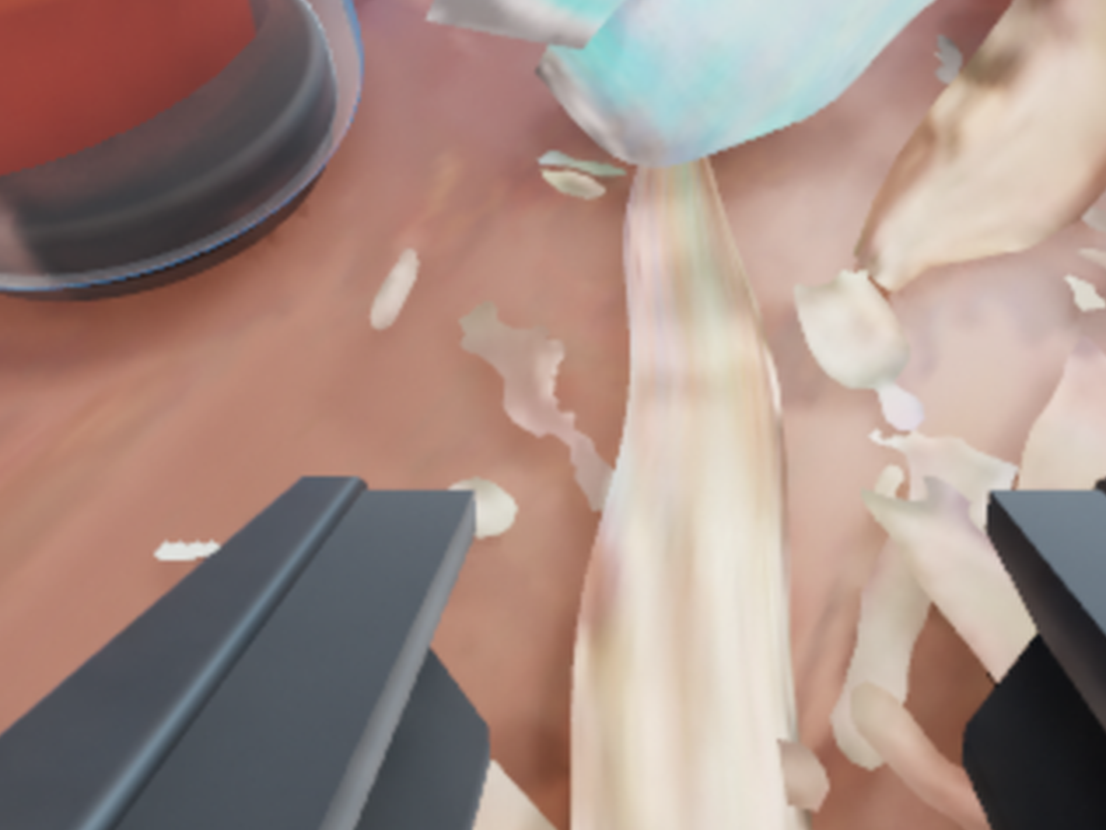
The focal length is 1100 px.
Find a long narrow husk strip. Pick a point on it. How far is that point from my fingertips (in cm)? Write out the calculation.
Where the fingertips would meet: at (728, 631), depth ≈ 7.8 cm
Long narrow husk strip: at (701, 709), depth ≈ 8.8 cm
Ahead = object depth - fingertip depth = 8.8 - 7.8 = 1.0 cm
Right of the fingertips ≈ -0.2 cm
Down from the fingertips ≈ 0.8 cm
Straight-line distance = √(ahead² + right² + down²) = √(1.0² + (-0.2)² + 0.8²) = 1.3 cm
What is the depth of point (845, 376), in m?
0.11
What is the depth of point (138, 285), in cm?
12.3
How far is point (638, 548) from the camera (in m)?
0.10
